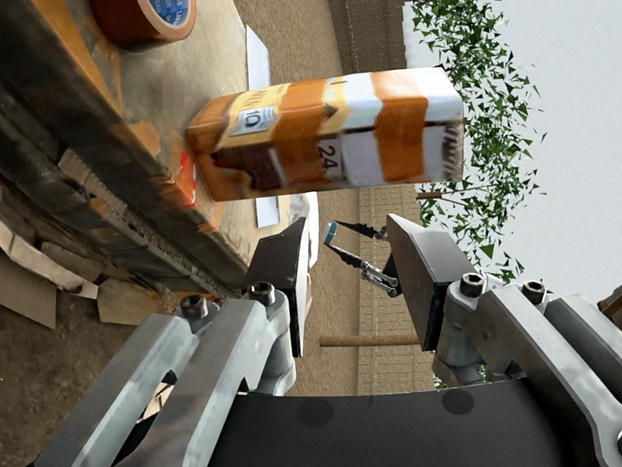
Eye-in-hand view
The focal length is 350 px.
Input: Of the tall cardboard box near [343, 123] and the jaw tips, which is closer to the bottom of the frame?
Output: the jaw tips
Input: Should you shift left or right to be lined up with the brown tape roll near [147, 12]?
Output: left
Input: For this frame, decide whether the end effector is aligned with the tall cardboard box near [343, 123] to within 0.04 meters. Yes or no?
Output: yes
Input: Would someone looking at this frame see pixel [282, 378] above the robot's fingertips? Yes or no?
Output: no
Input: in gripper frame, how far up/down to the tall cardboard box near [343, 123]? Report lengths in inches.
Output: up 0.6
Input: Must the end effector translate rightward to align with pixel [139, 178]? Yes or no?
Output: no
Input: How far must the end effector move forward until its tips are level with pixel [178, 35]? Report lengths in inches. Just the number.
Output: 7.0
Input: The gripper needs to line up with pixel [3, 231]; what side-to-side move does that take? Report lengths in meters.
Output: left 0.382
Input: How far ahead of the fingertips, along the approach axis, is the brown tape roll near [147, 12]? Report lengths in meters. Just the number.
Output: 0.134
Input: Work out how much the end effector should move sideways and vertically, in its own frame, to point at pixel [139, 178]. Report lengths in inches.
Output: left 7.5, then down 1.2
